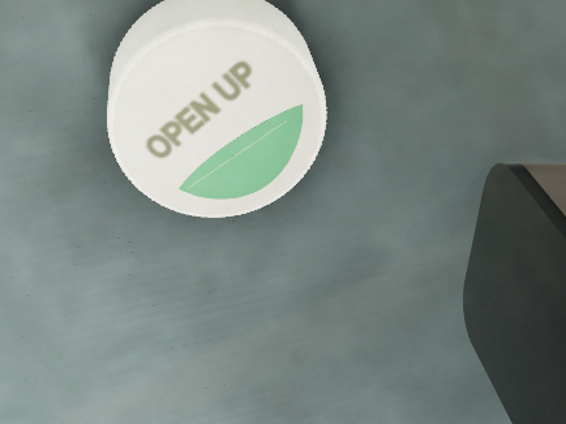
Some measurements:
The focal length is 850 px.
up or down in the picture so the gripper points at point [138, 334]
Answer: down
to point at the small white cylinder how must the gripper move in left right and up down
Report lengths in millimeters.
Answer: 3 mm to the left, then 4 mm up
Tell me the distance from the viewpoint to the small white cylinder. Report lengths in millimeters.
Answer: 115 mm
